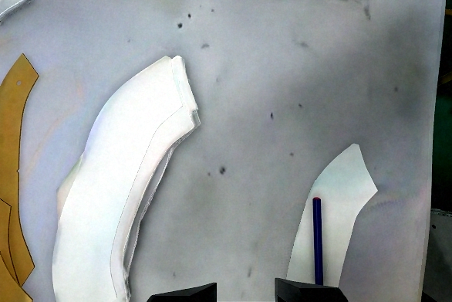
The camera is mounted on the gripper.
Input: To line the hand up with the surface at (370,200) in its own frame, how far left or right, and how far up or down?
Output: 121 millimeters to the right, then 56 millimeters up
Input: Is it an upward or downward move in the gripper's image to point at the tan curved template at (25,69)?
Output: up
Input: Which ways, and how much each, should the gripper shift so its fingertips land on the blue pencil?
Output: 67 millimeters to the right, then 38 millimeters up, then 48 millimeters forward
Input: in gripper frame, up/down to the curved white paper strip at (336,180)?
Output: 75 millimeters up
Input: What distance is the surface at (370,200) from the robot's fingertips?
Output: roughly 145 millimeters
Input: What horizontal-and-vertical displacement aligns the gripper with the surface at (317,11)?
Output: 72 millimeters to the right, then 244 millimeters up
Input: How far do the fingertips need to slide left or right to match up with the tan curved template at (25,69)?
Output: 218 millimeters to the left
